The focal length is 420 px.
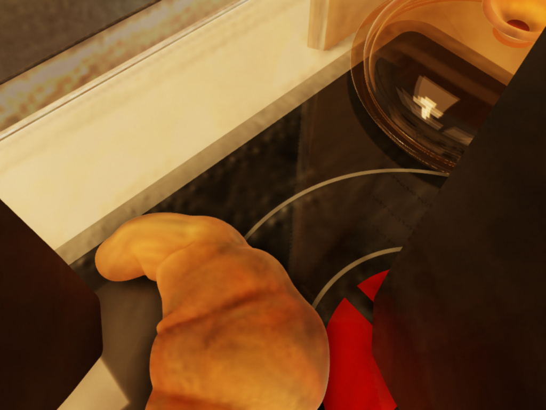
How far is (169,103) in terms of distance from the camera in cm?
13.6

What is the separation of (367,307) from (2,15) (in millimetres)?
265

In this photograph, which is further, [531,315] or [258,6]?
[258,6]

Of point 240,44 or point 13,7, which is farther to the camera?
point 13,7

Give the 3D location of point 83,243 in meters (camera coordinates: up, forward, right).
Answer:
(-0.010, 0.108, -0.048)

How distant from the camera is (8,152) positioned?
4.99 inches

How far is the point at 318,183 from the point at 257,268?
0.044 metres

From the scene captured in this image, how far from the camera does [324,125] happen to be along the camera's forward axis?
0.126m

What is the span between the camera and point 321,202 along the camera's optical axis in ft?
0.371

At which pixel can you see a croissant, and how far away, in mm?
(235, 354), 66 mm

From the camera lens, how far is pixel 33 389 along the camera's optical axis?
6.0 centimetres

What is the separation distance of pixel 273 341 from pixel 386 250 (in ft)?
0.162

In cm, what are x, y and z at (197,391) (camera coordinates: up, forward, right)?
(-3.1, 7.0, -1.3)

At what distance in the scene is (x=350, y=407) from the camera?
3.51 inches

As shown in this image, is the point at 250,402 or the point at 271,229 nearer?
the point at 250,402

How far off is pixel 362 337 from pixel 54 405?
0.062 meters

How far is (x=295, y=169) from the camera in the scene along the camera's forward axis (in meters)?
0.118

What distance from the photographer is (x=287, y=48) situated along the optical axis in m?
0.147
